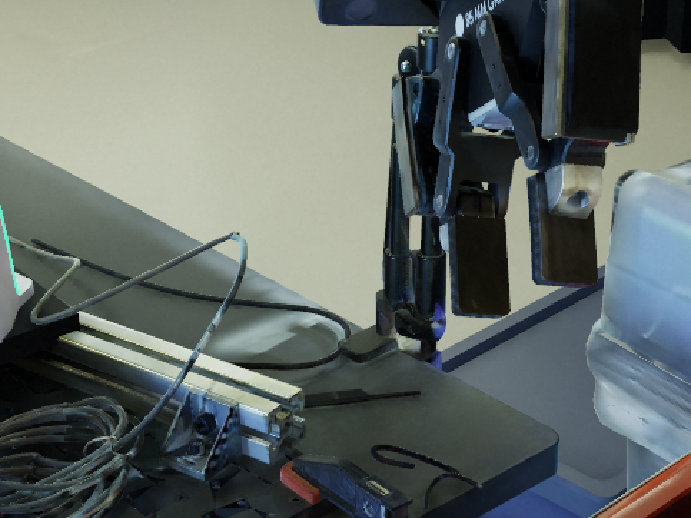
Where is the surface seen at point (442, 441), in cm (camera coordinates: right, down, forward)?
(6.6, 12.3, 102.9)

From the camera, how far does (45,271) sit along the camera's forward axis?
1286mm

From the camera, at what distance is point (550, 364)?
5.523 feet

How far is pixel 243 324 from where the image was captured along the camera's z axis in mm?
1189

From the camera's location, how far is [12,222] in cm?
138.1

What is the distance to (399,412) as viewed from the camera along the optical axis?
1.063m

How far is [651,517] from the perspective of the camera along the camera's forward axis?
30.94 inches

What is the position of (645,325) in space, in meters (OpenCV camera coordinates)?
(0.234, 0.052, 1.190)

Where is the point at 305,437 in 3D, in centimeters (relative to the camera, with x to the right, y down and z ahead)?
(-2.7, 11.9, 101.1)

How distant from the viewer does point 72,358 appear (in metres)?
1.066

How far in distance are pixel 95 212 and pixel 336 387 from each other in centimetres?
39.9

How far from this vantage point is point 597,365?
1237 millimetres

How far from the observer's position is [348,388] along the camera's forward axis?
1095 millimetres
